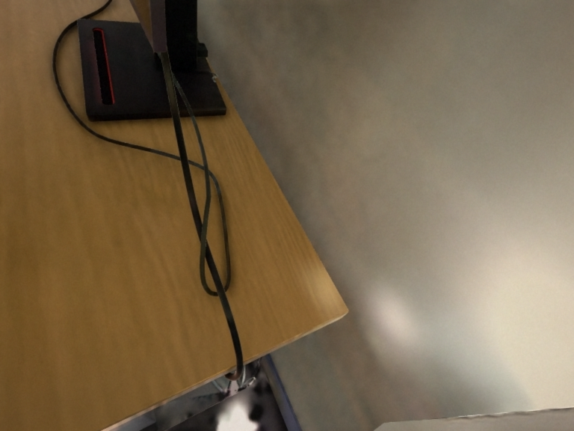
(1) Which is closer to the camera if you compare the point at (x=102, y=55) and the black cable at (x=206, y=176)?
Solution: the black cable at (x=206, y=176)
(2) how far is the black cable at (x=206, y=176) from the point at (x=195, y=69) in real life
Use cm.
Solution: roughly 32.0 centimetres
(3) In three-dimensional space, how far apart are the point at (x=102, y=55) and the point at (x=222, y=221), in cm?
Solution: roughly 37.5 centimetres
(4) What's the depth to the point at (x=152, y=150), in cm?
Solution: roughly 40.8 centimetres
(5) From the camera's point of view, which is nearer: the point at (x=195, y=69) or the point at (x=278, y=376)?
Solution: the point at (x=195, y=69)
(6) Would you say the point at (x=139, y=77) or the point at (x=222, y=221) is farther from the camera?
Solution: the point at (x=139, y=77)
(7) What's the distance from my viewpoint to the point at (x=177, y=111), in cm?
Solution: roughly 30.9 centimetres
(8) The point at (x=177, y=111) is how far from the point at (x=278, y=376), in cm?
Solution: roughly 89.4 centimetres
